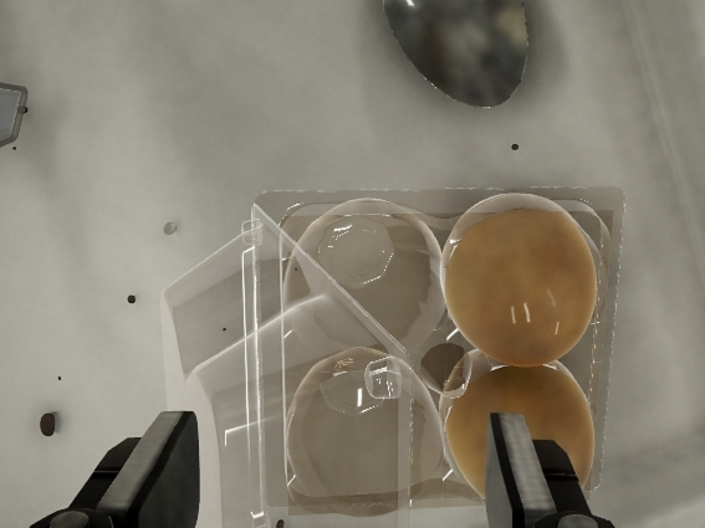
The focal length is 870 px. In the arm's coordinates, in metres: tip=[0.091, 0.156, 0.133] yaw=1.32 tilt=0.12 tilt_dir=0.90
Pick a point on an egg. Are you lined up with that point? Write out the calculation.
Egg: at (520, 256)
Going straight down, the gripper lands at: (321, 259)
Error right in the image ≈ 0.052 m
Error up in the image ≈ 0.018 m
Image right, in the arm's axes = (cos(yaw), sin(yaw)) = (cos(1.32), sin(1.32)) = (0.248, 0.969)
Image up, in the arm's axes = (-sin(yaw), cos(yaw)) = (-0.969, 0.248)
Move = error right · image right + error up · image up = 0.052 · (0.248, 0.969) + 0.018 · (-0.969, 0.248) = (-0.005, 0.055) m
Goal = tip + move = (0.091, 0.156) + (-0.005, 0.055) = (0.086, 0.211) m
Length of the move = √((-0.005)² + 0.055²) = 0.055 m
Lined up (within 0.02 m)? 0.055 ≥ 0.02, so no
